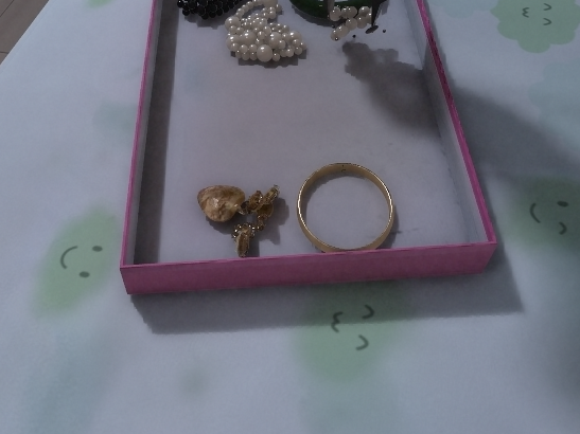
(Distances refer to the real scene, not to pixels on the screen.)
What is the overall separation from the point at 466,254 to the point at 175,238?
16.1 cm

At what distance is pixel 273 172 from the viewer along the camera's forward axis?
38.0 cm

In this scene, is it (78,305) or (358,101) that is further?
(358,101)

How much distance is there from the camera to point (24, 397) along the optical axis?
302 mm

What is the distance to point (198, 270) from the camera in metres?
0.314

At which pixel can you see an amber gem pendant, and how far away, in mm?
(218, 198), 354 mm

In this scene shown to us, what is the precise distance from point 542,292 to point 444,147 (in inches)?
4.25

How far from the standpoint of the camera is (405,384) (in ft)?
0.988

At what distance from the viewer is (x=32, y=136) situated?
409mm

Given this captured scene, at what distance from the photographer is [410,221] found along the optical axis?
1.165 feet

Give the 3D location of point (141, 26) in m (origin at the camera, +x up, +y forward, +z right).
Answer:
(0.149, 0.474, -0.116)

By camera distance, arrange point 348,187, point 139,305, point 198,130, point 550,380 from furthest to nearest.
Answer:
point 198,130
point 348,187
point 139,305
point 550,380

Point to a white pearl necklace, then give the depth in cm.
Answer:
(248, 37), 43.7 cm

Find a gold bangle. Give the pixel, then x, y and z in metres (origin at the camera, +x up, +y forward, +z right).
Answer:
(321,170), at (0.028, 0.372, 0.019)

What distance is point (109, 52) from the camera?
0.458 meters

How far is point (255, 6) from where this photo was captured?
0.480 metres

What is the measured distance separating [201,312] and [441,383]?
0.128 meters

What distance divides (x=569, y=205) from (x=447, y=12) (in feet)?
0.623

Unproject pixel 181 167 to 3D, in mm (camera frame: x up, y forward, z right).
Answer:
(31, 383, -68)
